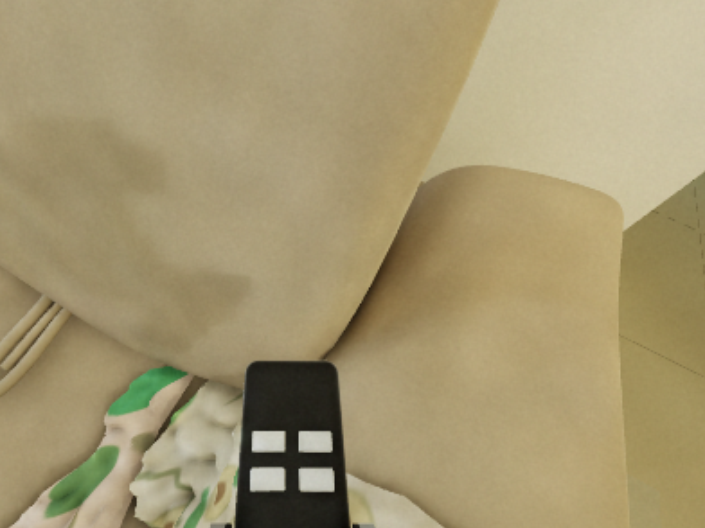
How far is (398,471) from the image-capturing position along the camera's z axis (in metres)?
0.228

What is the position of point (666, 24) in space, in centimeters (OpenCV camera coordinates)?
(39.2, -30.5, 63.6)

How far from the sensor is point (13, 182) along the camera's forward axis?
0.942 feet

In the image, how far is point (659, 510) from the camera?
903 mm

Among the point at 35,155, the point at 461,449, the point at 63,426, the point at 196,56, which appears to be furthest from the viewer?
the point at 63,426

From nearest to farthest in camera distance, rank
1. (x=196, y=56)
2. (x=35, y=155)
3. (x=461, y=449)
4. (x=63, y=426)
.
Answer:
1. (x=196, y=56)
2. (x=461, y=449)
3. (x=35, y=155)
4. (x=63, y=426)

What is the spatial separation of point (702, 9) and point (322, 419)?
735mm

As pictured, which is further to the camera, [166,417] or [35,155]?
[166,417]

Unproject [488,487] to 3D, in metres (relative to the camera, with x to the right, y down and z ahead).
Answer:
(0.071, 0.125, 0.225)

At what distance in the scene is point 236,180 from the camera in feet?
0.799

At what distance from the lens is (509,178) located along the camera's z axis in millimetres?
421

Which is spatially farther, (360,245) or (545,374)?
(545,374)

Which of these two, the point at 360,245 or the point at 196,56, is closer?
the point at 196,56

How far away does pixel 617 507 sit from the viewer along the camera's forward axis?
234 mm

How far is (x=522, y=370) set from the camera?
0.280 meters

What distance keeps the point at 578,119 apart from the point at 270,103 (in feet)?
2.203

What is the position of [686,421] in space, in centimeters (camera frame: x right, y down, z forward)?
(76.2, 38.4, 106.6)

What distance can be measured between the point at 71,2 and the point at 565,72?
693 millimetres

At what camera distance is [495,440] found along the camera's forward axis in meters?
0.244

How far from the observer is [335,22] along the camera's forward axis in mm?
196

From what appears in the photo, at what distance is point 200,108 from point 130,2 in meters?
0.060

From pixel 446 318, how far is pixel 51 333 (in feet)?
1.212

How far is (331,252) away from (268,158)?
0.227 ft
